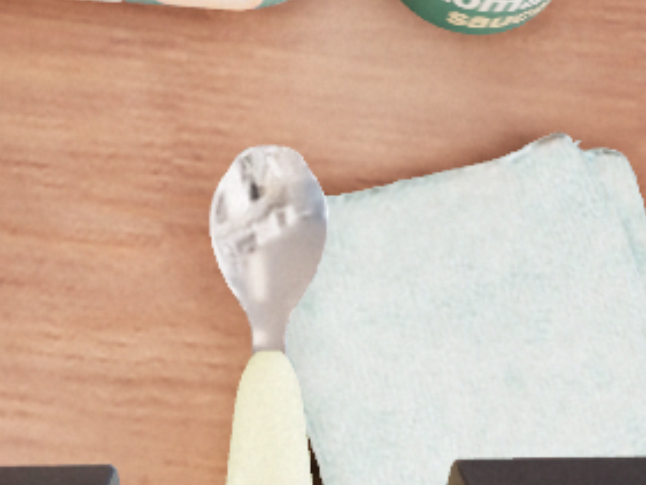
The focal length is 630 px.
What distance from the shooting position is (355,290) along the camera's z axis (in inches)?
7.25

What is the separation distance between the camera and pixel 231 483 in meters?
0.146

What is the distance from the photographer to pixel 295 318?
0.181 m

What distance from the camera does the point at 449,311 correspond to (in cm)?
18.6

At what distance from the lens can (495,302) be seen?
0.188 metres

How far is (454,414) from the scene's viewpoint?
0.182 metres

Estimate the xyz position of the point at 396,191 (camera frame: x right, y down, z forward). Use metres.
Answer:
(0.021, -0.015, 0.190)

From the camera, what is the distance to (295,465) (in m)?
0.147

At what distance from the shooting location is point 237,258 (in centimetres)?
16.7
